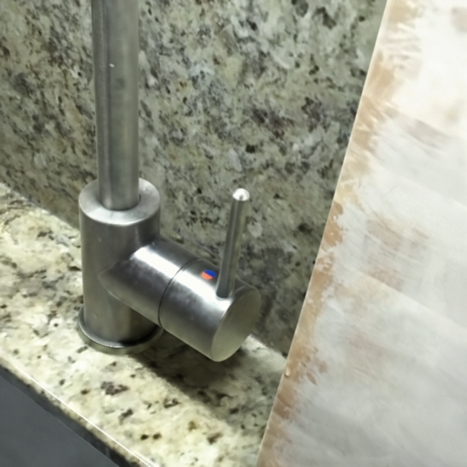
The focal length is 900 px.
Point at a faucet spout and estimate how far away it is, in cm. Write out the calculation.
Location: (124, 28)
Endpoints: (94, 105), (138, 105)
Size in the image = 138 − 94 = 44 px
True size ≈ 2.4 cm
Depth = focal length × true size / size in the image = 900 × 2.4 / 44 = 49.1 cm
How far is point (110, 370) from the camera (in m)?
0.57
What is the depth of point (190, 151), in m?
0.55
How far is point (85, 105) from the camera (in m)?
0.59
